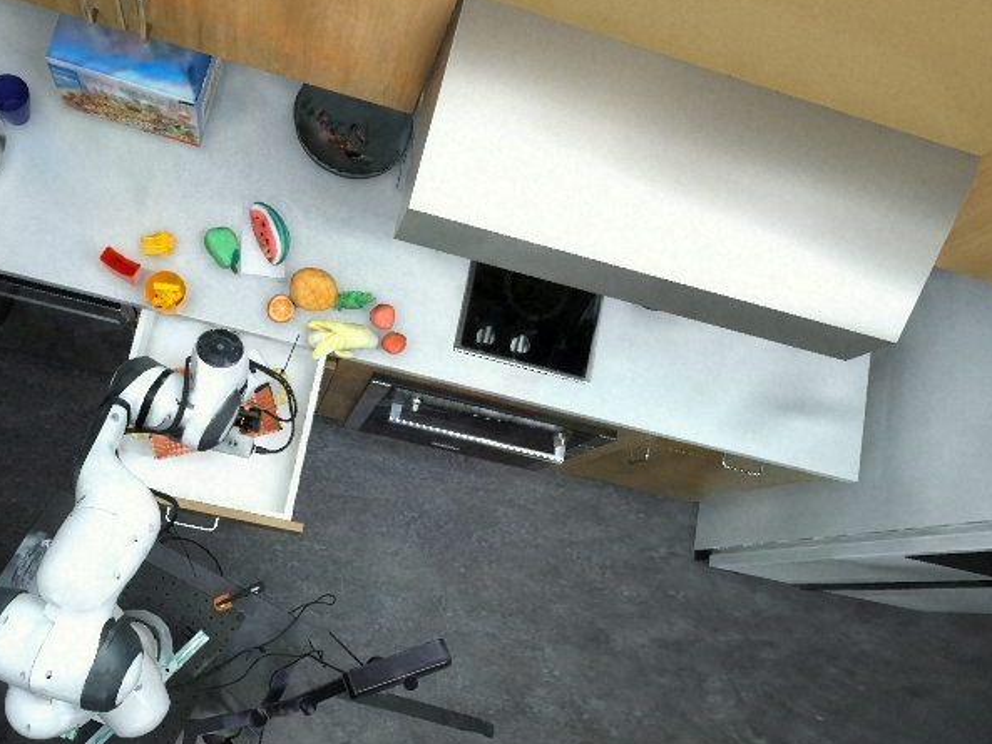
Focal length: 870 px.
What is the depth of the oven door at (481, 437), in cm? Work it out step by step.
Physical span ≈ 56.1 cm
Opposite edges: (353, 406), (566, 459)
Span in pixels = sqrt((566 - 353)^2 + (459 - 406)^2) = 219 px
Depth = focal length * physical span / span in pixels = 870 * 56.1 / 219 = 222.9 cm
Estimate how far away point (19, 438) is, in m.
2.497
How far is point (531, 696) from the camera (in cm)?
267.3
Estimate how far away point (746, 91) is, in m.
1.157
